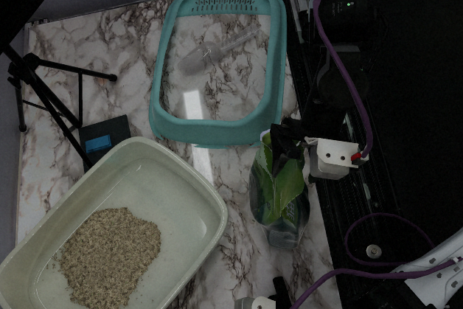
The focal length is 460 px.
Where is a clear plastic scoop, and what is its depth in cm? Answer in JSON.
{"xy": [209, 56], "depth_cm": 114.9}
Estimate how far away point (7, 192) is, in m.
1.122
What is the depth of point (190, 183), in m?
1.033
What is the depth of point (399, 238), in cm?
93.6
